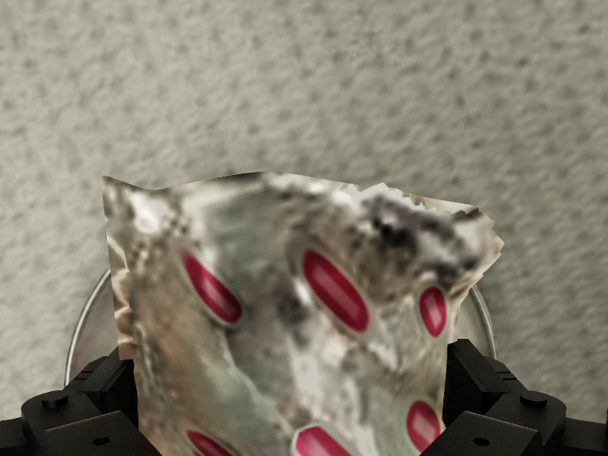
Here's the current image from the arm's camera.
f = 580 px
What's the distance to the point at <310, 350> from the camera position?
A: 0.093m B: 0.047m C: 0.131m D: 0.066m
C

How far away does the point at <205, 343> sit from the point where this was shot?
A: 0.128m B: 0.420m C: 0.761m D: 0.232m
A

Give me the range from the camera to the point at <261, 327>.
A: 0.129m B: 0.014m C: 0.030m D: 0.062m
A

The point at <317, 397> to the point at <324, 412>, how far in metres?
0.004m

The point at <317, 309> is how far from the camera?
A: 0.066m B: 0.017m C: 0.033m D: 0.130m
D

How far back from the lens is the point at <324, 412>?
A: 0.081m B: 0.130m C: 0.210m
B

